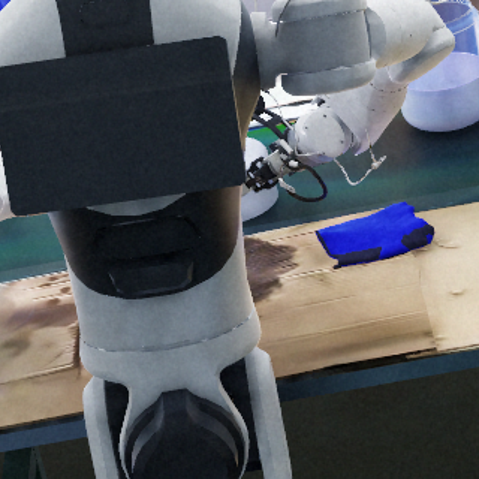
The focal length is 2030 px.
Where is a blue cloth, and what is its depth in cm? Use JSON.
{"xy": [371, 232], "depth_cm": 303.3}
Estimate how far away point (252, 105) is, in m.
2.445
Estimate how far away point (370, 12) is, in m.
2.524
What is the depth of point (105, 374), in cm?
249.9
